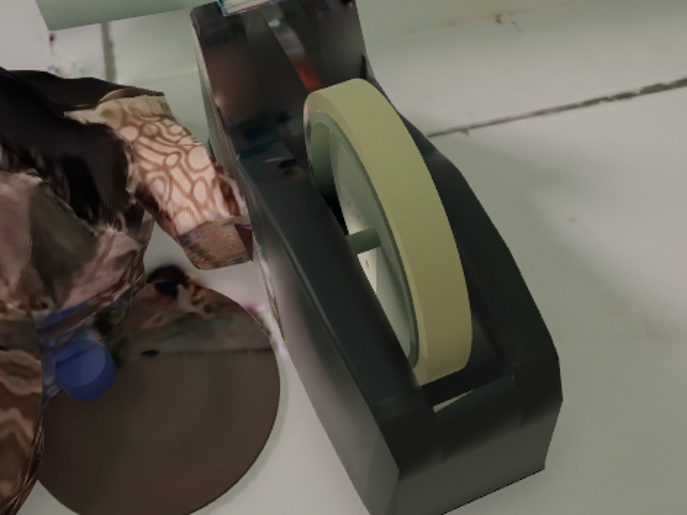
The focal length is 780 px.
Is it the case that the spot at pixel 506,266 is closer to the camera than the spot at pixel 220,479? yes
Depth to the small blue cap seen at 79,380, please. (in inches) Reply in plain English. I'd say 9.7 in.
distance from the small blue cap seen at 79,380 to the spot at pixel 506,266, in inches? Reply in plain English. Roughly 5.4 in in a straight line.
